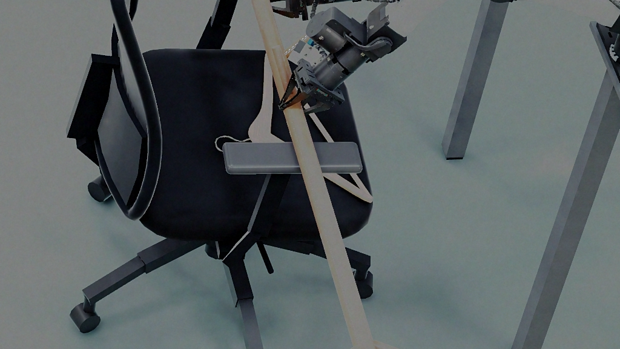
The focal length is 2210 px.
Pixel x=542, y=188 has a depth from the camera of 5.1 metres.
The camera sees pixel x=123, y=146 at a depth of 4.2 metres.
Between pixel x=413, y=280 and pixel x=597, y=7, the nearer to the camera turns out to be pixel x=597, y=7.
The z-distance from the camera to the light wooden clothes hanger @ x=264, y=122 is 4.5 metres.
From the camera's viewpoint, the closer of pixel x=473, y=165 and pixel x=97, y=86 is pixel x=97, y=86.
Along the camera's viewing axis, pixel x=148, y=205 is 4.2 metres out.
